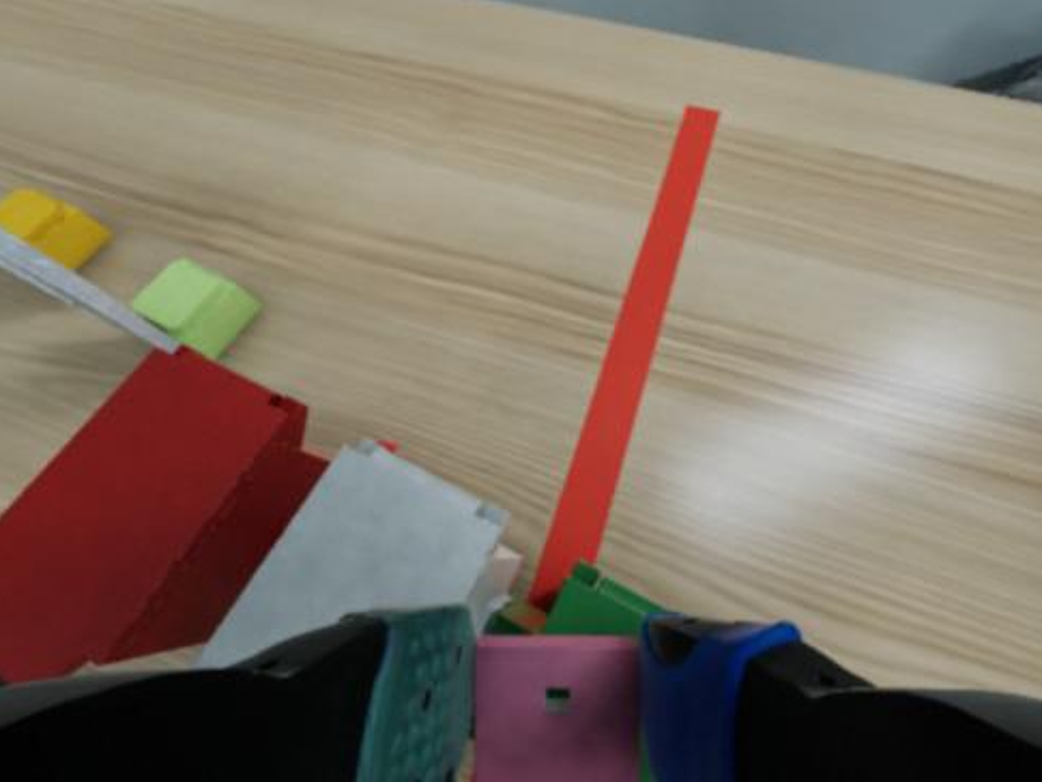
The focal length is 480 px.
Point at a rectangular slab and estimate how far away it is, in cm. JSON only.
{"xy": [548, 776], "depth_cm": 7.4}
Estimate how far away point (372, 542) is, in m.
0.111
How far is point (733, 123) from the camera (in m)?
0.277
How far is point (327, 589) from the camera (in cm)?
10.7
